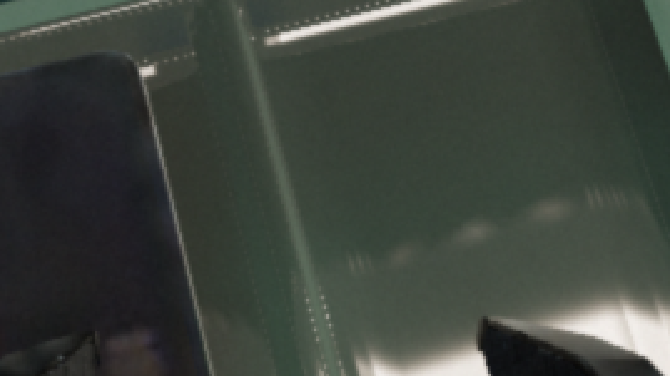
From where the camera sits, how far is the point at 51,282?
12.8 centimetres

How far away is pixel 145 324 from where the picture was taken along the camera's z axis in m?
0.13

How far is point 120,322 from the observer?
12.9cm

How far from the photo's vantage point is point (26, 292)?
127mm

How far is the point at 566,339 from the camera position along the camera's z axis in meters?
0.09

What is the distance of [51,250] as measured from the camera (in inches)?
5.12

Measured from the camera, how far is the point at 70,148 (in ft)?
0.44

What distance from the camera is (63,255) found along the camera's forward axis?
130 millimetres

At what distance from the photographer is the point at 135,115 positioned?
13.7 centimetres
